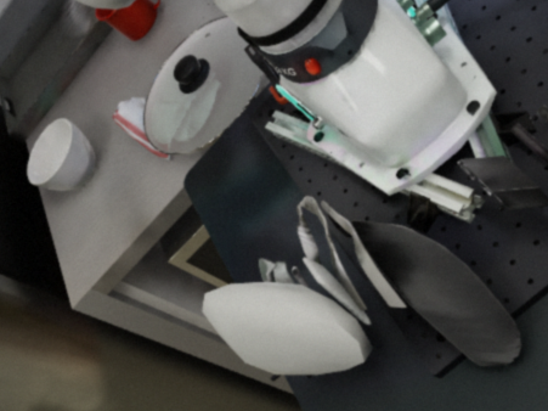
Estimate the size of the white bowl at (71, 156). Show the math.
Actual size ≈ 11.6 cm
Edge pixels: (48, 188), (77, 129)
Size in the image = √((77 − 48)² + (188 − 129)²) = 66 px
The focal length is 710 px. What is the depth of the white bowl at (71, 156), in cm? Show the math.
Depth = focal length × actual size ÷ size in the image = 710 × 11.6 ÷ 66 = 124.8 cm
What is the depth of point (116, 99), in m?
1.320
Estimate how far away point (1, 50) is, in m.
1.643
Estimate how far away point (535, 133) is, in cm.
65.5
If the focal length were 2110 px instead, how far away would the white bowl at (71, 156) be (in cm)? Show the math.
Depth = focal length × actual size ÷ size in the image = 2110 × 11.6 ÷ 66 = 370.8 cm
